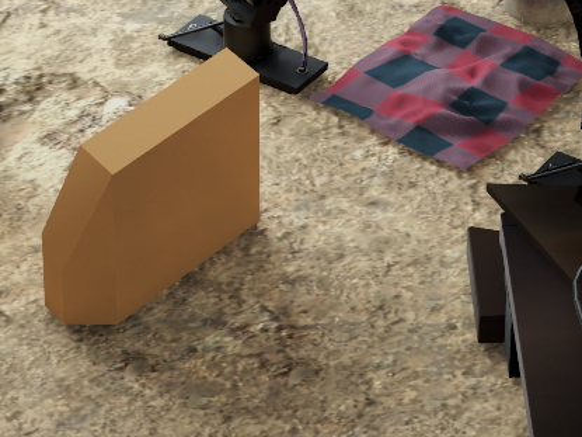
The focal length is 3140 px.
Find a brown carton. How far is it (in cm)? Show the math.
Location: (139, 179)
Edges: (43, 275), (259, 116)
Size in the image = √((259 − 43)² + (275 − 116)²) = 268 px
True size ≈ 32.1 cm
Distance = focal length × true size / size in the image = 3140 × 32.1 / 268 = 376.1 cm
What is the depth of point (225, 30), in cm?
412.9
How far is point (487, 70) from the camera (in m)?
4.13
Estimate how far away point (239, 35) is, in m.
4.11
